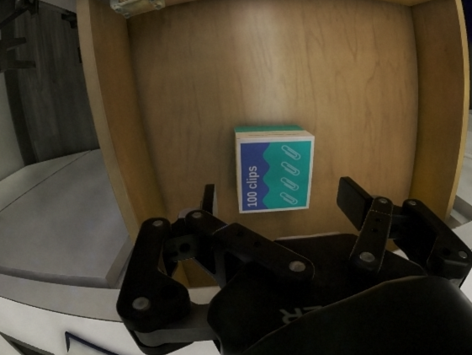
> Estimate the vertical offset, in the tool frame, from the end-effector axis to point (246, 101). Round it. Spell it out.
five centimetres up
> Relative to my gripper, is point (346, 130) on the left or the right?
right
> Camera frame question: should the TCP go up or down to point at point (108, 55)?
up
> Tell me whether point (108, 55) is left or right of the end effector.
left
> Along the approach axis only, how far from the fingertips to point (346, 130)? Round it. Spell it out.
ten centimetres
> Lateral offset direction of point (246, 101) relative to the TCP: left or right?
left
